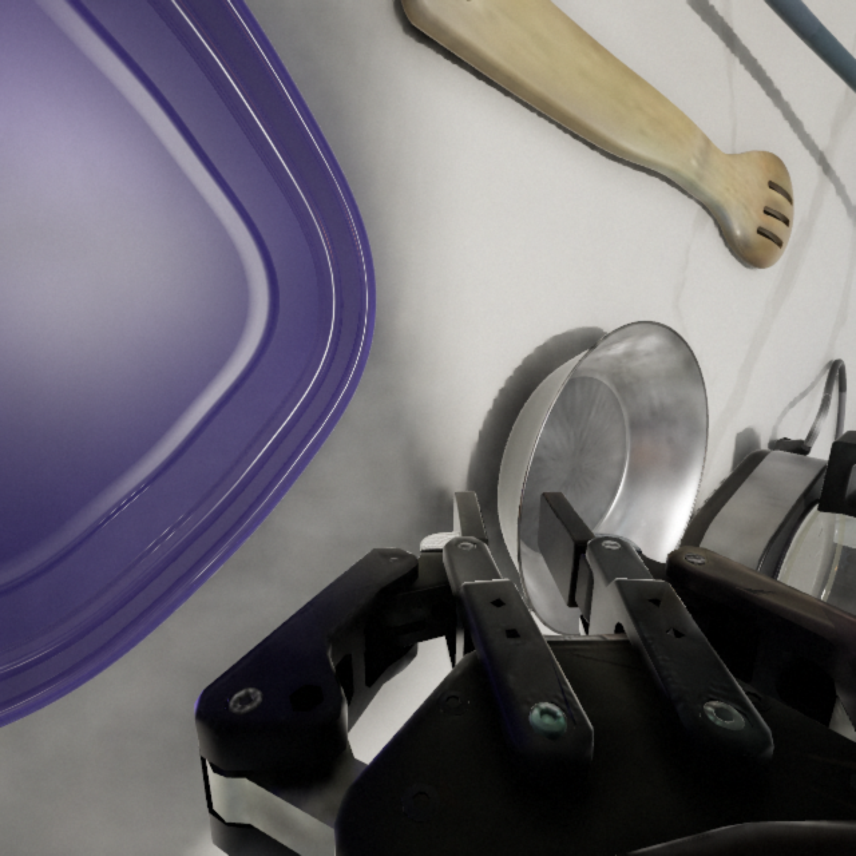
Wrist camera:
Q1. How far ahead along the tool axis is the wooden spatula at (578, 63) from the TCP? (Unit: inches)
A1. 1.3

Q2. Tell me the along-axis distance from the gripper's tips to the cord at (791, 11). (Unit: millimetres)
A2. 85

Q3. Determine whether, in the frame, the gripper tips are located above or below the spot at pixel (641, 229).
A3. Below.

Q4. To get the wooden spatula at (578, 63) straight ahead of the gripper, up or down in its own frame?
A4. up

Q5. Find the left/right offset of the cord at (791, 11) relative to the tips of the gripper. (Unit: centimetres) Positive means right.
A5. 12.8

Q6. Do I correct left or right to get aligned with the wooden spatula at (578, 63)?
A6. right

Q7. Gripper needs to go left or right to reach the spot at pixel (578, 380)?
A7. right

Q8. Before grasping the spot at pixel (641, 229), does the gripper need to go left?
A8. No.

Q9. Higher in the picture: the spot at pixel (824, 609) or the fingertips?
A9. The fingertips.

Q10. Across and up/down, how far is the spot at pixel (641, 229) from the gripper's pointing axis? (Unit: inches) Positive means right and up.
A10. (2.8, 4.1)

